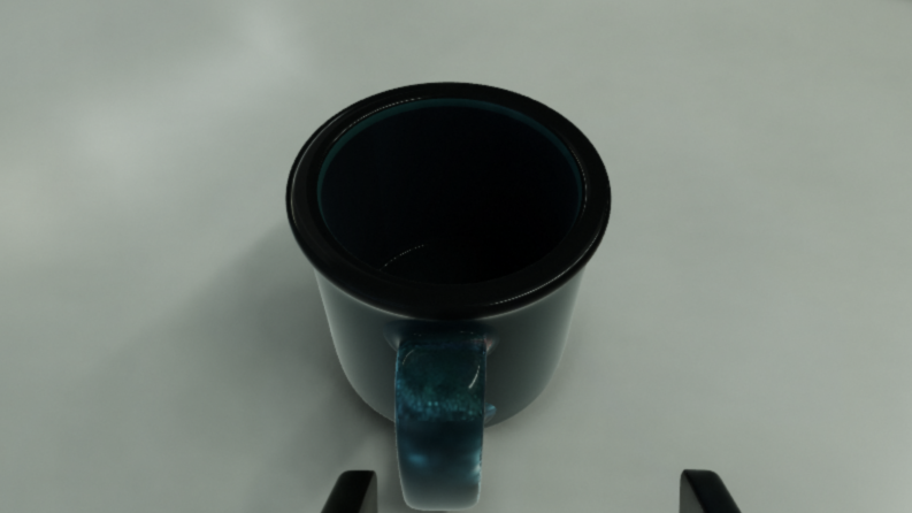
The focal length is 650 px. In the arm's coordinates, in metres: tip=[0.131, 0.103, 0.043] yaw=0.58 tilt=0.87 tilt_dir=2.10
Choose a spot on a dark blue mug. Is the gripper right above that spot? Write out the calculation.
Dark blue mug: at (442, 223)
Going straight down, the gripper lands: below the image
Error right in the image: about -0.028 m
Error up in the image: about 0.142 m
Image right, in the arm's axes = (cos(yaw), sin(yaw)) = (cos(0.58), sin(0.58)) = (0.836, 0.548)
Image up, in the arm's axes = (-sin(yaw), cos(yaw)) = (-0.548, 0.836)
Move = error right * image right + error up * image up = -0.028 * (0.836, 0.548) + 0.142 * (-0.548, 0.836) = (-0.101, 0.103) m
Target = tip + move = (0.131, 0.103) + (-0.101, 0.103) = (0.030, 0.206) m
Length of the move = sqrt((-0.101)^2 + 0.103^2) = 0.144 m
Lined up (within 0.02 m)? 0.144 >= 0.02, so no
